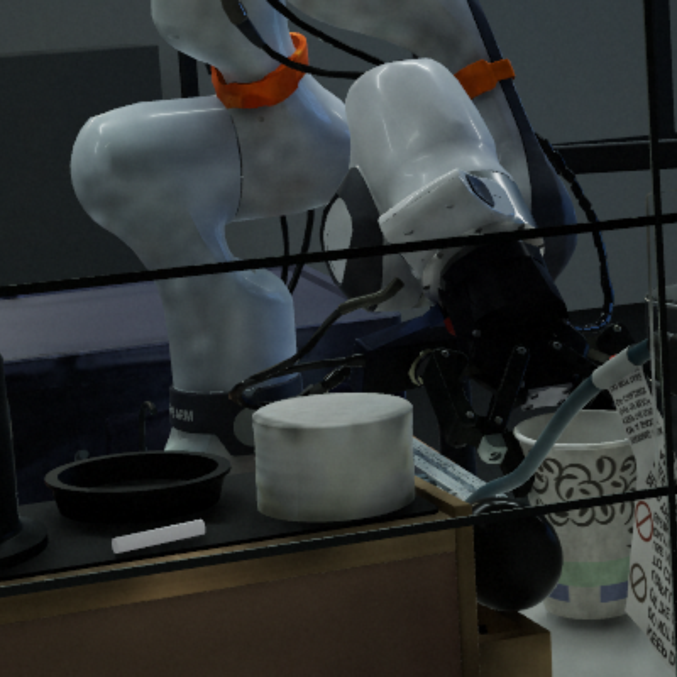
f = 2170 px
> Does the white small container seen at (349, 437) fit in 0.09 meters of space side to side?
yes
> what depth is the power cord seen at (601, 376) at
approx. 0.946 meters
